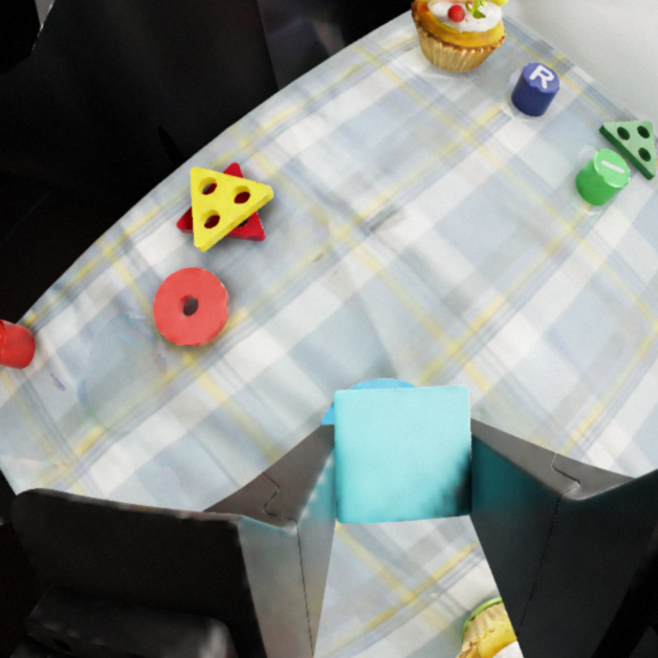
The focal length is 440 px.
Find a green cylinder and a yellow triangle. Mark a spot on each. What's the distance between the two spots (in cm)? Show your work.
Green cylinder: pixel (601, 166), depth: about 22.8 cm
Yellow triangle: pixel (201, 177), depth: about 24.2 cm
Offset across the image: about 24.2 cm
Depth offset = 24.2 - 22.8 = 1.4 cm
Straight-line distance = sqrt(offset across the image^2 + depth offset^2) = sqrt(24.2^2 + 1.4^2) = 24.2 cm
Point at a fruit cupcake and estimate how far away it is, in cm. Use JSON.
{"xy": [462, 35], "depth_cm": 24.2}
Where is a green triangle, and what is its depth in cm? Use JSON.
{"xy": [631, 143], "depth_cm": 25.8}
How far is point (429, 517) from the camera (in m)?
0.084
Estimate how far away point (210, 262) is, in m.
0.244
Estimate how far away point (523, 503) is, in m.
0.066
